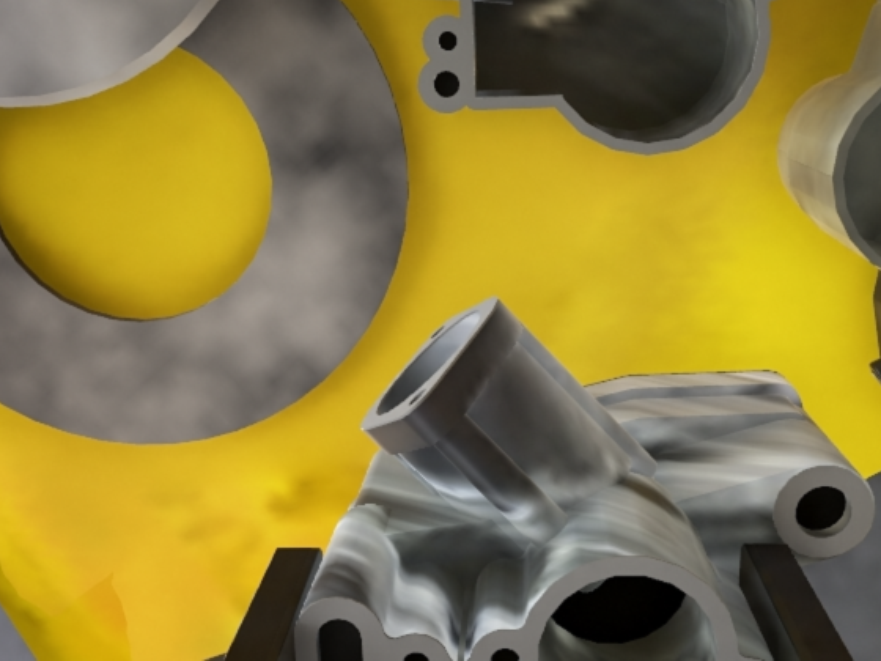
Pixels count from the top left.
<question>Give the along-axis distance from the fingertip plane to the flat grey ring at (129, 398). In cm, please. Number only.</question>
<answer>7.6</answer>
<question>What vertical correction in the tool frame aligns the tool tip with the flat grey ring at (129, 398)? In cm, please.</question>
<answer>0.8 up</answer>
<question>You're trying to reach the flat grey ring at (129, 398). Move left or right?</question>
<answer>left</answer>
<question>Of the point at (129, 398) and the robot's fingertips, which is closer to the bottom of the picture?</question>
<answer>the robot's fingertips</answer>
